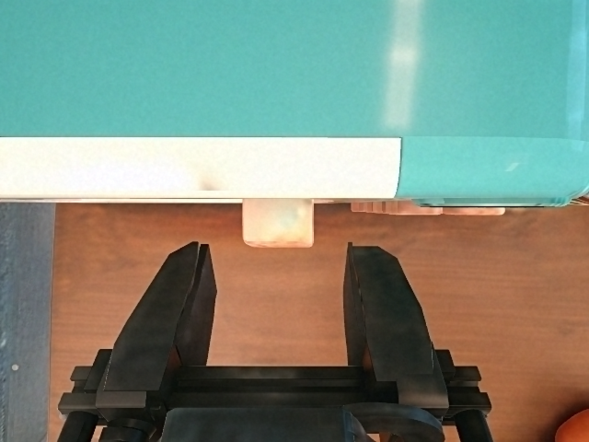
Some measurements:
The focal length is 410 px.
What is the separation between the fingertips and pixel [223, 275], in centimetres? 11.1
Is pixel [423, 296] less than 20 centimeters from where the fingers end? yes
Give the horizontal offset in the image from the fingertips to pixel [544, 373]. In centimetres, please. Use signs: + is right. +15.2
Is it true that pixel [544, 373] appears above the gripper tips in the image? no
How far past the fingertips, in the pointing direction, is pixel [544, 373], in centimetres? 3.1
